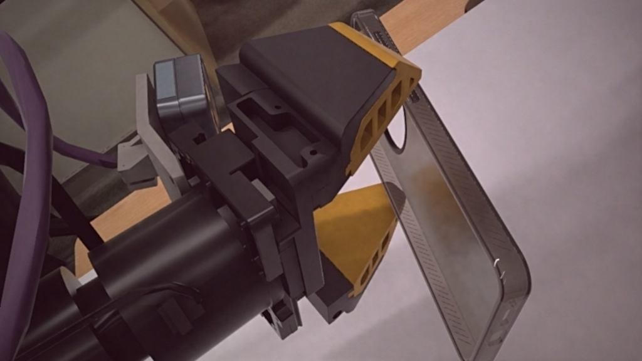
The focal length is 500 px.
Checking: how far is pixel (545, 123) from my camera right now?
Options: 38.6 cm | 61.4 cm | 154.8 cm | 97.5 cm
38.6 cm
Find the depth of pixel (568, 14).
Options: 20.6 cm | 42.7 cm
42.7 cm
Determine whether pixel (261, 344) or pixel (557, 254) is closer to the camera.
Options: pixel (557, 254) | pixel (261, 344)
pixel (557, 254)
